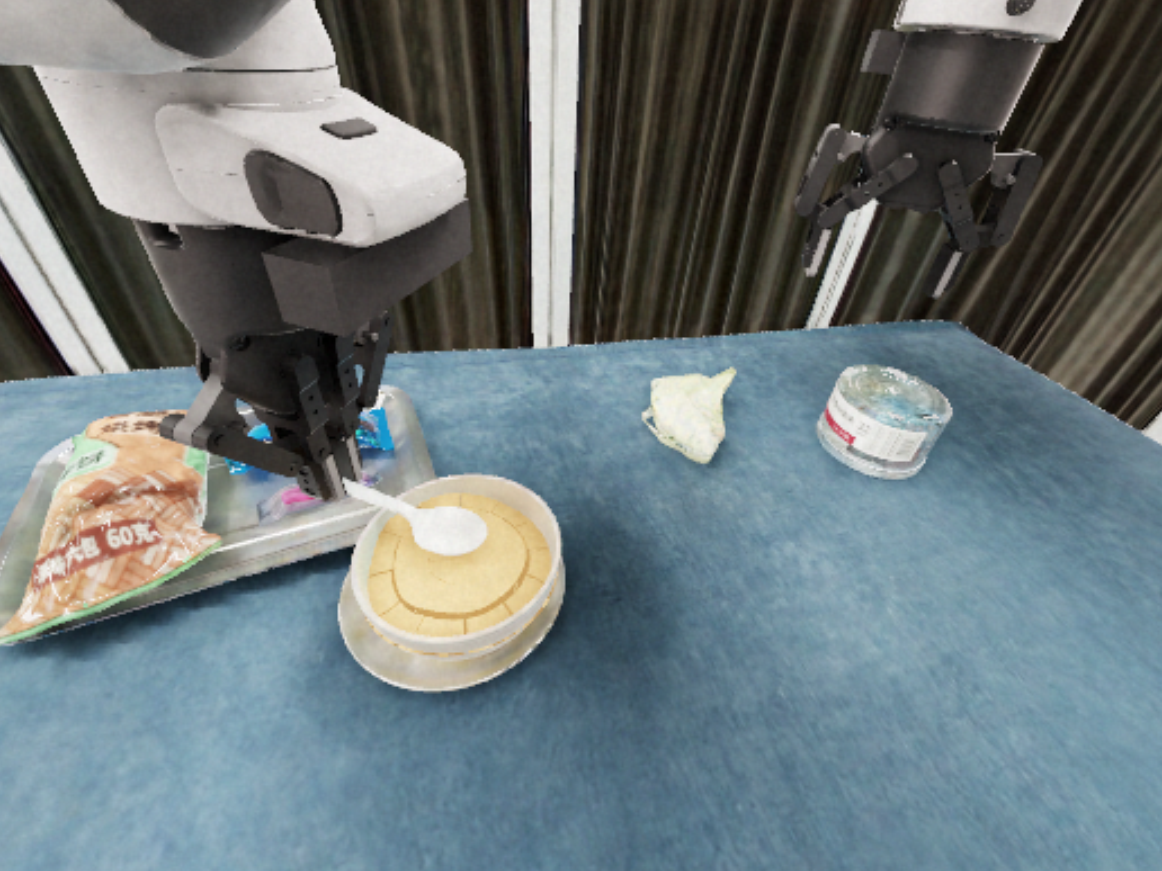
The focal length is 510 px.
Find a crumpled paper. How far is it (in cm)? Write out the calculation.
Position in the image: (681, 417)
Endpoints: (651, 404), (722, 417)
Size in the image = sqrt((722 - 651)**2 + (417 - 404)**2) = 72 px
True size ~ 6.9 cm
Distance from the camera = focal length * true size / size in the image = 510 * 6.9 / 72 = 48.9 cm
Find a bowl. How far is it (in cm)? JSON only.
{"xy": [510, 489], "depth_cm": 34.1}
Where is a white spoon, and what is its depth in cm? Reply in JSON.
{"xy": [426, 525], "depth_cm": 30.9}
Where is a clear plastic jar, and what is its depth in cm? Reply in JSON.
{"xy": [908, 428], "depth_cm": 43.0}
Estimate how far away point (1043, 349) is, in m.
0.742
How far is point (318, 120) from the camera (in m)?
0.174
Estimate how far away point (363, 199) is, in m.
0.158
